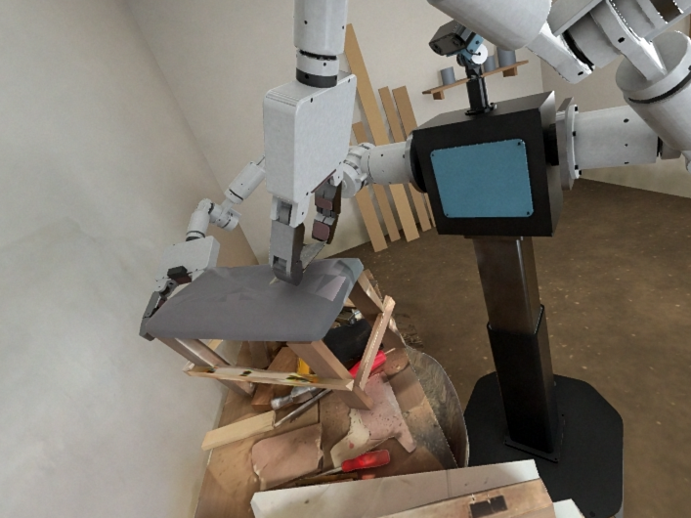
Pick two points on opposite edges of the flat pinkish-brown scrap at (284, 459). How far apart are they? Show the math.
True span ≈ 12.7 cm
Opposite edges: (254, 469), (322, 447)
Apparent span = sqrt((322 - 254)^2 + (469 - 447)^2) = 71 px
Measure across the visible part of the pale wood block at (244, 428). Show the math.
True span ≈ 15.3 cm
Opposite edges: (202, 443), (275, 418)
Apparent span = sqrt((275 - 202)^2 + (443 - 418)^2) = 77 px
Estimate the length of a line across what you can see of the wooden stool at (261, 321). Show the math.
True span ≈ 48.7 cm
Opposite edges: (158, 309), (403, 339)
Apparent span = sqrt((403 - 158)^2 + (339 - 309)^2) = 247 px
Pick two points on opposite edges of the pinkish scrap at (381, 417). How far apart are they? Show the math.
True span ≈ 7.2 cm
Opposite edges: (364, 425), (400, 410)
Apparent span = sqrt((400 - 364)^2 + (425 - 410)^2) = 39 px
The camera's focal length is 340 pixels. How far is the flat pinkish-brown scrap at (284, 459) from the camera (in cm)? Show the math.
Distance from the camera = focal length * true span / apparent span = 340 * 12.7 / 71 = 60.8 cm
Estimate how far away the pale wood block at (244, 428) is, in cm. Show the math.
Distance from the camera = focal length * true span / apparent span = 340 * 15.3 / 77 = 67.6 cm
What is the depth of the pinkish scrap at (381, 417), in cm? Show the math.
Distance from the camera = focal length * true span / apparent span = 340 * 7.2 / 39 = 62.8 cm
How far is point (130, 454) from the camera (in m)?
1.14
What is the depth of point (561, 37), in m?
0.41
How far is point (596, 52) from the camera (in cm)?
39.6
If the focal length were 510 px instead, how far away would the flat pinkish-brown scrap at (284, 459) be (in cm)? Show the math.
Distance from the camera = focal length * true span / apparent span = 510 * 12.7 / 71 = 91.2 cm
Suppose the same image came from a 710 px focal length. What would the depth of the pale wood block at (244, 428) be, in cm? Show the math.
Distance from the camera = focal length * true span / apparent span = 710 * 15.3 / 77 = 141.1 cm
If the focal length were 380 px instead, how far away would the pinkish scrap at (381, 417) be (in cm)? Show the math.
Distance from the camera = focal length * true span / apparent span = 380 * 7.2 / 39 = 70.2 cm
